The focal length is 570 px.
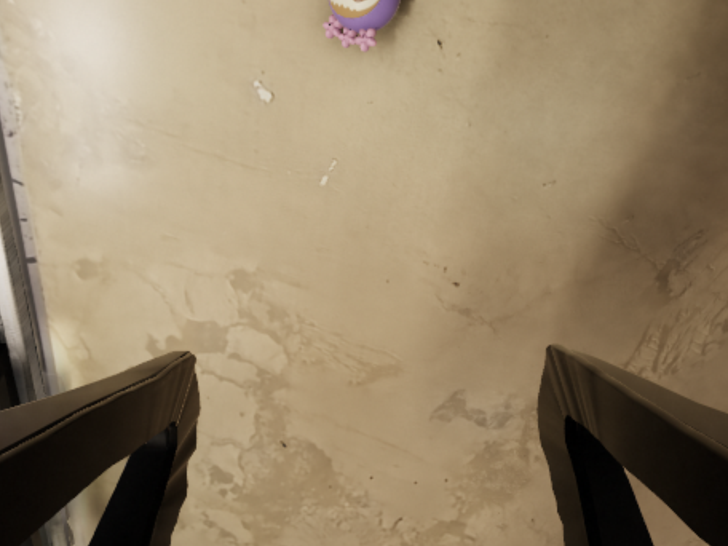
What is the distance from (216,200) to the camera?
0.288m

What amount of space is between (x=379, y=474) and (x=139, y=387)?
369 millimetres

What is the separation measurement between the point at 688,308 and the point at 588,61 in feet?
0.594

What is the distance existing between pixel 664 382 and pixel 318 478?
251 millimetres

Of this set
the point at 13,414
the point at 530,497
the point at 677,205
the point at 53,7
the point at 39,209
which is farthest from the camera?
the point at 530,497

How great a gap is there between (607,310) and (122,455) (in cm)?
33.1

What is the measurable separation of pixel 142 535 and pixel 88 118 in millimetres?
227

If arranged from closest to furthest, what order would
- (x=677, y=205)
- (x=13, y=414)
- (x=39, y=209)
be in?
1. (x=13, y=414)
2. (x=39, y=209)
3. (x=677, y=205)

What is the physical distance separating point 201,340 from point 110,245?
76mm

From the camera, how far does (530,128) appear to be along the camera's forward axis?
0.280 metres

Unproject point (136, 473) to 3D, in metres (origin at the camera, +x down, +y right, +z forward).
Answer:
(0.032, -0.036, 0.091)

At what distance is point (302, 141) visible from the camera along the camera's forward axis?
0.900ft

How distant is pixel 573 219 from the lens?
0.312m

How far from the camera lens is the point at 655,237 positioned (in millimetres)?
324

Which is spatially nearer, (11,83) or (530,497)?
(11,83)

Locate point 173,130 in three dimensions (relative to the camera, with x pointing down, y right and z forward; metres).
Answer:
(-0.067, -0.089, 0.266)

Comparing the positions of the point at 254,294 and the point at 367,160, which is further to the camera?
the point at 254,294

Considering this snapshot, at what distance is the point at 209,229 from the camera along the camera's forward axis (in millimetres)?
297

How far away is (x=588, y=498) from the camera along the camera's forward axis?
87 millimetres

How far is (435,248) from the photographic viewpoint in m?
0.314

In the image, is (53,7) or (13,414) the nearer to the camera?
(13,414)

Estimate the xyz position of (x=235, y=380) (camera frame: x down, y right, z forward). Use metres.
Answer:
(0.067, -0.080, 0.357)

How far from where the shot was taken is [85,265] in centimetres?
30.3
